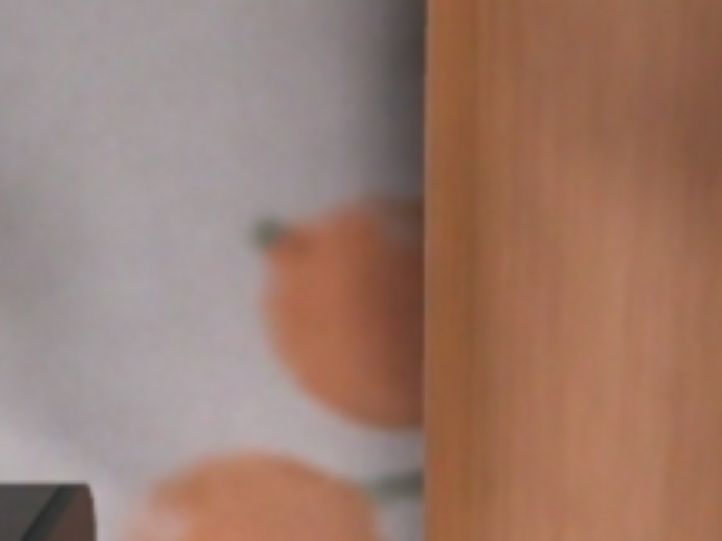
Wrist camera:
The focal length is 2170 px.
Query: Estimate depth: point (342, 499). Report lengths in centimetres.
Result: 17.8 centimetres
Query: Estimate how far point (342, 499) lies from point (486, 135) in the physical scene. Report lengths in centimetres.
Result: 4.9 centimetres
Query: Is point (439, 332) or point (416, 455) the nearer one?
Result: point (439, 332)
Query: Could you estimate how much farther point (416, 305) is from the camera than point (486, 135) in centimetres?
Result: 3.1 centimetres
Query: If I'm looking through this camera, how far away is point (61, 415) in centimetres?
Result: 17.5 centimetres
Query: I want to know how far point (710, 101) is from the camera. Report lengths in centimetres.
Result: 13.3 centimetres
